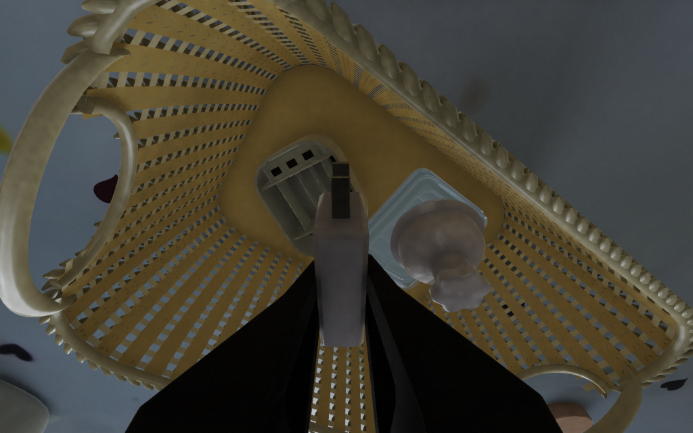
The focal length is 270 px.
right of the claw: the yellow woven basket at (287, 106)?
No
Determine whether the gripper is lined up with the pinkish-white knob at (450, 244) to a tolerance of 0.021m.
No
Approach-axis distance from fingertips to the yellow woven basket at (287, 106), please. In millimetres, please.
Approximately 57mm
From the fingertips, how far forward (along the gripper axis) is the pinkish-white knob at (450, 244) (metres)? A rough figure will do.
Approximately 0.02m
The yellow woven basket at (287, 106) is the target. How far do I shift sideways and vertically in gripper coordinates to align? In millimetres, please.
Left 27mm; up 56mm
